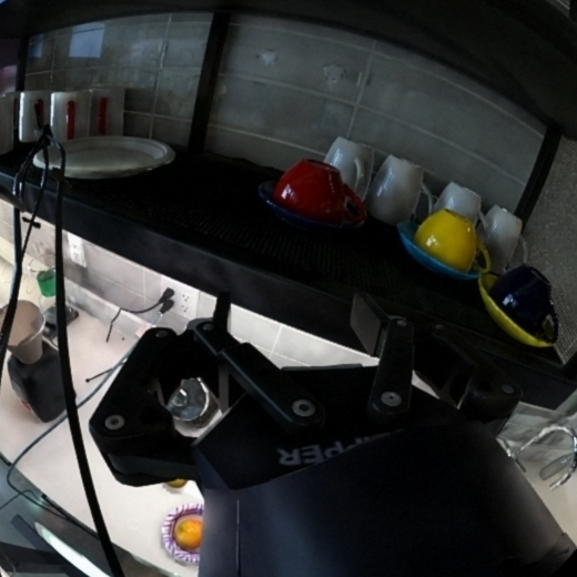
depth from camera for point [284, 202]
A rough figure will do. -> 0.32 meters.
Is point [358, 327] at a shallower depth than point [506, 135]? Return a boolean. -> True
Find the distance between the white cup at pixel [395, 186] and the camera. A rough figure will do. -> 0.41 meters.
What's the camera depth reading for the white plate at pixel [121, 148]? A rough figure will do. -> 0.41 meters.
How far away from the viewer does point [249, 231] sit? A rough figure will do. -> 0.29 meters.
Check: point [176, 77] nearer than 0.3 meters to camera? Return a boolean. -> False
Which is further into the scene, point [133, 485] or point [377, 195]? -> Point [377, 195].
